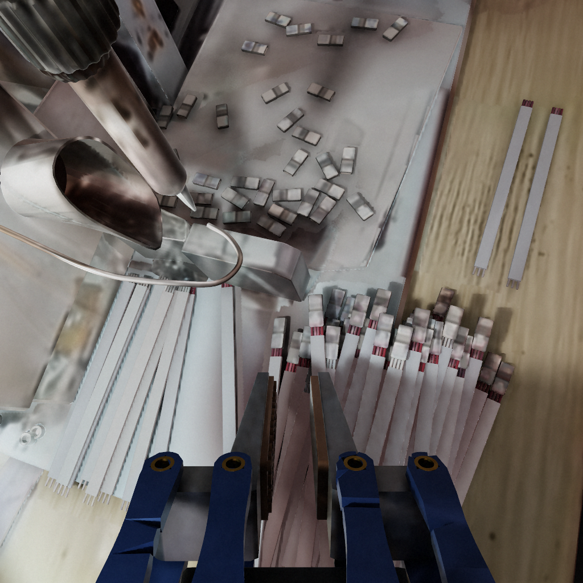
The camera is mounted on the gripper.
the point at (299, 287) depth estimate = 209 millimetres
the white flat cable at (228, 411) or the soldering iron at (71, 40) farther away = The white flat cable
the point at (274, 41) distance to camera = 272 millimetres
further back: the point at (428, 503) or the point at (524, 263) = The point at (524, 263)
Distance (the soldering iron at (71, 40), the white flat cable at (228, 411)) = 170 millimetres
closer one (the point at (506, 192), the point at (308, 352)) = The point at (308, 352)
